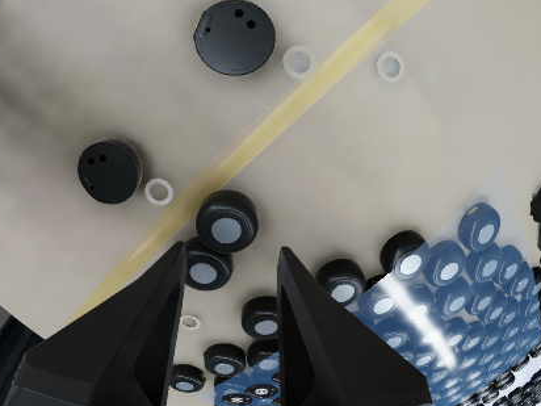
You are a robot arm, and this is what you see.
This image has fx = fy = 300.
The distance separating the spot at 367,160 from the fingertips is 0.076 m.
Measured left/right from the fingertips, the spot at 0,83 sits 0.122 m left.
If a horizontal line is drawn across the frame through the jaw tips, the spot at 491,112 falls above it.
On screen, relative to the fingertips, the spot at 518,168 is higher.
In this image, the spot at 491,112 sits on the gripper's right.
